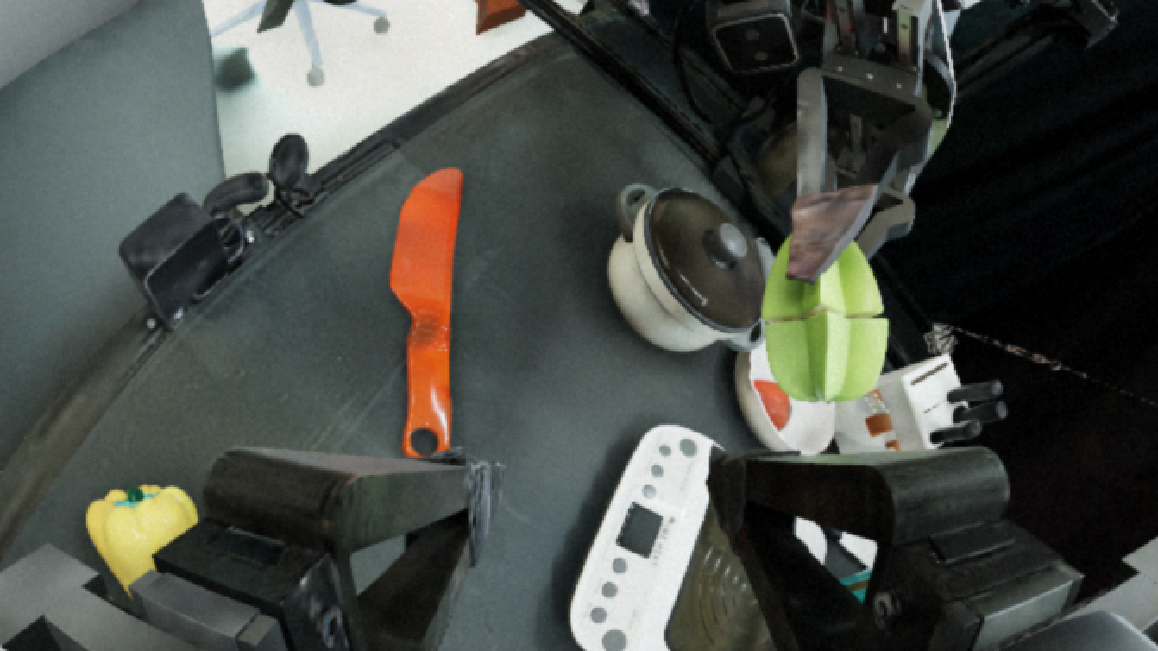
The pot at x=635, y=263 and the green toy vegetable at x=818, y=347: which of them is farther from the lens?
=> The pot
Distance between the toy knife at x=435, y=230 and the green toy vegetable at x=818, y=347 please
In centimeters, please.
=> 23.0 centimeters
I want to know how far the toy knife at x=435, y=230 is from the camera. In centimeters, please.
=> 29.3 centimeters
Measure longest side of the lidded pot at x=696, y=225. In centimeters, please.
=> 11.3 centimeters
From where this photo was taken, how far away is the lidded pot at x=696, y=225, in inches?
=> 13.1 inches
